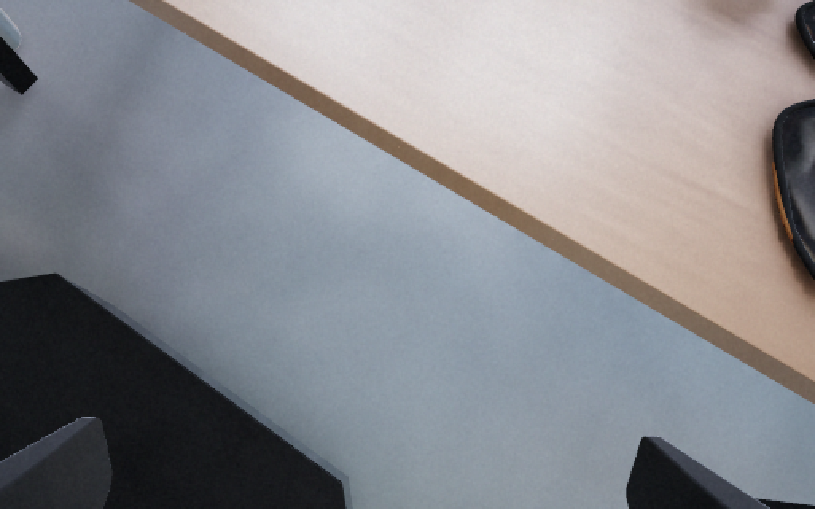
Are my fingertips within 100 mm of point x=645, y=118?
=> No
Are my fingertips within 200 mm of point x=725, y=2?
=> No
Are my fingertips within 140 mm of point x=631, y=107?
=> No
